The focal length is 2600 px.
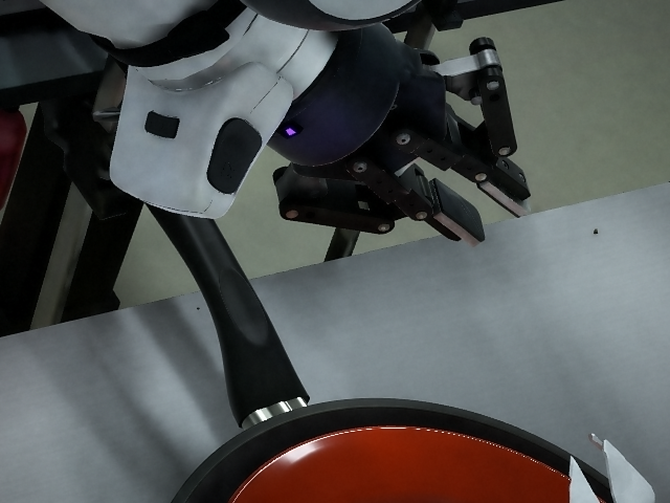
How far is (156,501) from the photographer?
1.338 metres

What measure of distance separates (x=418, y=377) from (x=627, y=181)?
5.473ft

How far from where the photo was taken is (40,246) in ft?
5.173

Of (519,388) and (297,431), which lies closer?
(297,431)

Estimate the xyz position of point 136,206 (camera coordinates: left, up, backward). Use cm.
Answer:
(12.2, 2.7, -159.7)

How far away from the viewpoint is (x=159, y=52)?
1.073 metres

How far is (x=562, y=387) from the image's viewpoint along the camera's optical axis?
148.6cm

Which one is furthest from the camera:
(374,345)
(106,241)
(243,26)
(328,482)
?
(106,241)

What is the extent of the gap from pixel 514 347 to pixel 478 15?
192mm

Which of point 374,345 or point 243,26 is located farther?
point 374,345

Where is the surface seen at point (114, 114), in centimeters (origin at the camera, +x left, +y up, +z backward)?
(10.4, 6.4, -122.1)

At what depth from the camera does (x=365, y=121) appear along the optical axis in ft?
3.745

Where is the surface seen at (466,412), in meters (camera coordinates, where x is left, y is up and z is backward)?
(-0.069, -0.085, -1.368)

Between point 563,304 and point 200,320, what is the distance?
0.760ft

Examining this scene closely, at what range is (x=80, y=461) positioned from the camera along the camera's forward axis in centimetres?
134.0

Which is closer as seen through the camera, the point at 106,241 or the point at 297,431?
the point at 297,431

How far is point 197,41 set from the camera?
106.7 cm

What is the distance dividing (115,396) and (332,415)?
0.121m

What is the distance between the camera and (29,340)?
4.546 feet

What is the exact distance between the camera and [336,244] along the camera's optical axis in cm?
156.5

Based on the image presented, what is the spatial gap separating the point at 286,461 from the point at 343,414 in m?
0.064

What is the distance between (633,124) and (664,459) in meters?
1.725

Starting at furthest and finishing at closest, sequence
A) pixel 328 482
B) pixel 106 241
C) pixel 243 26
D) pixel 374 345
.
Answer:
1. pixel 106 241
2. pixel 374 345
3. pixel 328 482
4. pixel 243 26
